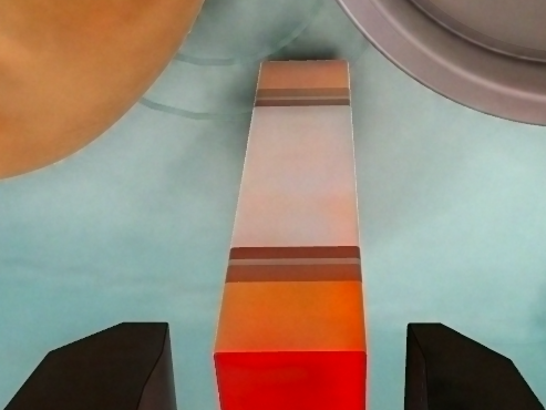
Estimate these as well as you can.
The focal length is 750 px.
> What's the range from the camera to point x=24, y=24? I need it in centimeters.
The depth is 9.4 cm.
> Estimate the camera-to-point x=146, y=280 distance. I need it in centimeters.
That's 16.8 cm.
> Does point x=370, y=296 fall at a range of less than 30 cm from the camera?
yes
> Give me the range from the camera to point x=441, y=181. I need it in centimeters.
It's roughly 15.0 cm from the lens.
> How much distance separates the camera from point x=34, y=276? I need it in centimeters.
The camera is 16.7 cm from point x=34, y=276.
